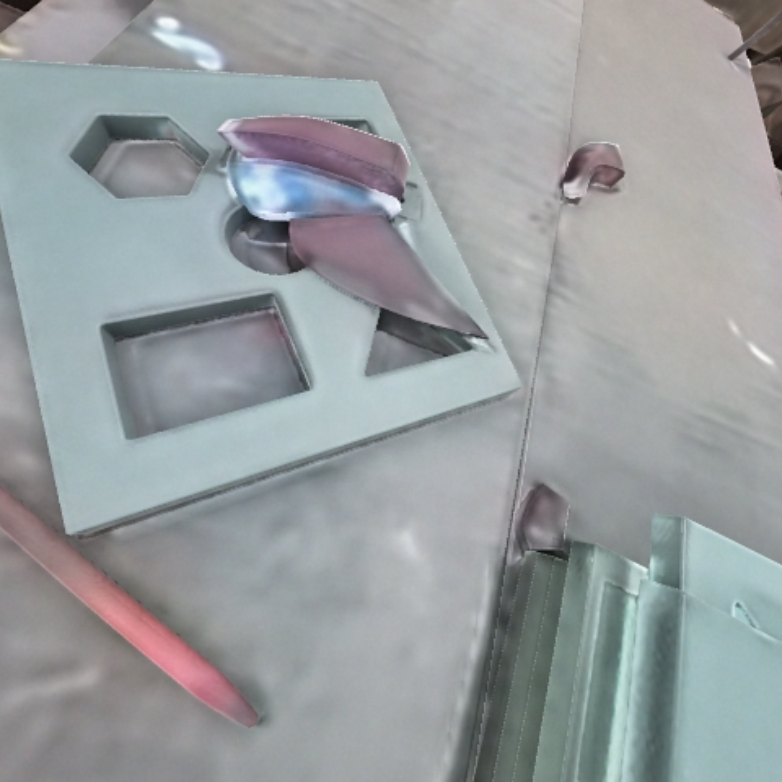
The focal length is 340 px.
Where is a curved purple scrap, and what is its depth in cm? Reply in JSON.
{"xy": [269, 183], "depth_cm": 10.3}
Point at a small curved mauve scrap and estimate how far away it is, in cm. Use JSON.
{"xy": [592, 157], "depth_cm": 16.2}
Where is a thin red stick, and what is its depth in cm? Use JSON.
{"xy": [33, 541], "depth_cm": 7.1}
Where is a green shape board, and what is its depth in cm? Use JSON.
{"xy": [171, 253], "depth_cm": 9.3}
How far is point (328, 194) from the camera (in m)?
0.11
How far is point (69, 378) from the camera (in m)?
0.08
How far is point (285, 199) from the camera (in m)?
0.10
